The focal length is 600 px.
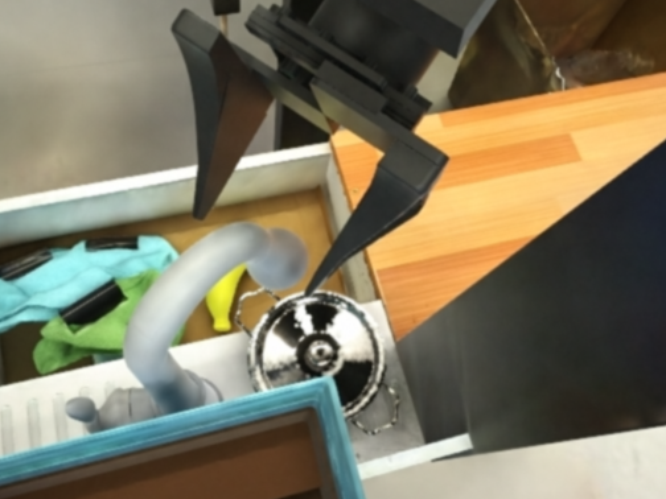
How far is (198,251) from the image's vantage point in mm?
259

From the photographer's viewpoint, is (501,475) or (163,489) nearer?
(163,489)

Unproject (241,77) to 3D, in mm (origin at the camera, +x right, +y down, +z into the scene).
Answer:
(-42, -80, 275)

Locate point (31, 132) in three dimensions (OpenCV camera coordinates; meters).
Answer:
(-0.583, -0.226, 1.136)

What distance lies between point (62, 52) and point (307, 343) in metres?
1.057

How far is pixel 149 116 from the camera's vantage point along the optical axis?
3.868 ft

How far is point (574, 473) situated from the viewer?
102.3cm

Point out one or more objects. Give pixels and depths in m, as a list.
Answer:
- gray faucet [156, 321]: 0.252 m
- light blue cloth [29, 295]: 0.508 m

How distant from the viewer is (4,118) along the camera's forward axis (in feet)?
3.742

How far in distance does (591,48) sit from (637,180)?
1.322m

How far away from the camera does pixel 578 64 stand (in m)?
1.306

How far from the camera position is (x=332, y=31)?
0.252 meters

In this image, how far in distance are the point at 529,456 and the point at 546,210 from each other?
0.634 m

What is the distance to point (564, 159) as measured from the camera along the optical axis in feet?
1.838

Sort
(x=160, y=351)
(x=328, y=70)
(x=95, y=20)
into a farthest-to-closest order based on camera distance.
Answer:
(x=95, y=20), (x=160, y=351), (x=328, y=70)

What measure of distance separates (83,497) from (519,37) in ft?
2.817

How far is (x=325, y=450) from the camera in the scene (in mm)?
303

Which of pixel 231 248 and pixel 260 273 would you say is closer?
pixel 231 248
